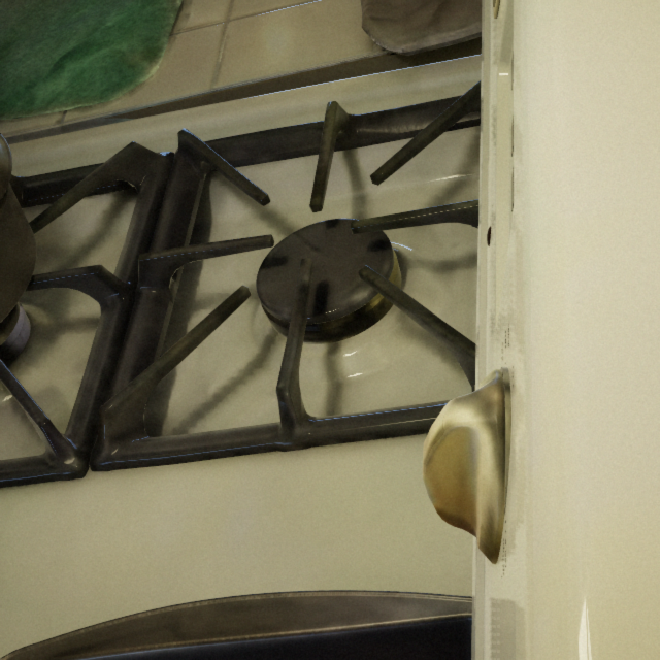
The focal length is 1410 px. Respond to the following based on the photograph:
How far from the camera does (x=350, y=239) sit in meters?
0.793

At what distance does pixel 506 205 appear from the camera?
0.501 m

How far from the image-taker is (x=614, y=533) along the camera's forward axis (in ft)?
0.912

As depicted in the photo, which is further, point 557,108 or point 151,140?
point 151,140

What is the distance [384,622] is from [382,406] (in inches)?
9.28

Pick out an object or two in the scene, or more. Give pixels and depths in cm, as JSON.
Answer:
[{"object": "grate", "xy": [168, 248], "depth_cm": 83.3}, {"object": "stove dial", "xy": [461, 448], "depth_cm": 38.5}]

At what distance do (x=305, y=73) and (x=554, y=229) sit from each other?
58.4 cm

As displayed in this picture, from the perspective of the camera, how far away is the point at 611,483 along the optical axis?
11.30 inches

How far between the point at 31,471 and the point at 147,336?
0.102m

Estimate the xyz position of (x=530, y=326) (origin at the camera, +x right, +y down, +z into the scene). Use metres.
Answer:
(0.048, -0.001, 0.335)

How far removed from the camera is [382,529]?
2.117 feet

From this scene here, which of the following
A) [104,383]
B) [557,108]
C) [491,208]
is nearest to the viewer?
[557,108]

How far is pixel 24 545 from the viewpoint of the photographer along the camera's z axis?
0.705 m

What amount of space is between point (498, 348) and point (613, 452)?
14.9 cm

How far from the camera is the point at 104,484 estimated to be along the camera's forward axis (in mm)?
719

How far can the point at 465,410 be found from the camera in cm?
38.1

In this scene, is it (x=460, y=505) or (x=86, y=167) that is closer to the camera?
(x=460, y=505)

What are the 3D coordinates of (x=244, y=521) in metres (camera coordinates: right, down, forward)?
(-0.041, 0.091, 0.673)
